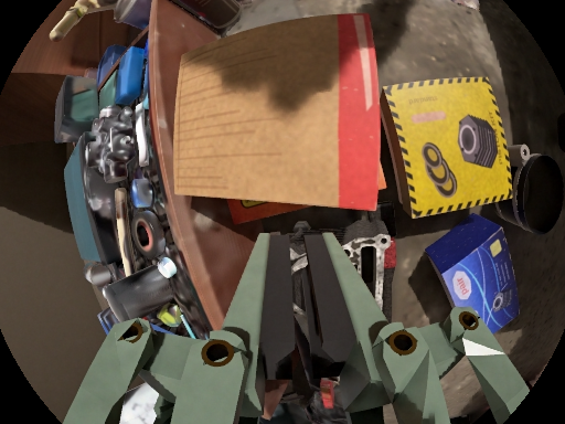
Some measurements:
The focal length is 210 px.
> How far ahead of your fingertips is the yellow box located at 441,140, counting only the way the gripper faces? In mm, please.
Close to 82 mm.
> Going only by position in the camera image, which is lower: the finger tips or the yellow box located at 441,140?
The finger tips are lower in the camera image.
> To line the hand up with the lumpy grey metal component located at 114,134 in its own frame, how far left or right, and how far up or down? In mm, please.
Go 236 mm left and 72 mm up.
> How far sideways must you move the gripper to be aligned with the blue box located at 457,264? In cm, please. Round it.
My estimate is 17 cm right.
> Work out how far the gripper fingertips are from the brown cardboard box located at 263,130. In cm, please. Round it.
My estimate: 8 cm.
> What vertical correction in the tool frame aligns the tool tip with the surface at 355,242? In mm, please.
Move 50 mm down.
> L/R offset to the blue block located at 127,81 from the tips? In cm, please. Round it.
23 cm left, more or less.
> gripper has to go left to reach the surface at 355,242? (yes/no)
no
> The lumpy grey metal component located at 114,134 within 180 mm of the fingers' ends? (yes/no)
no
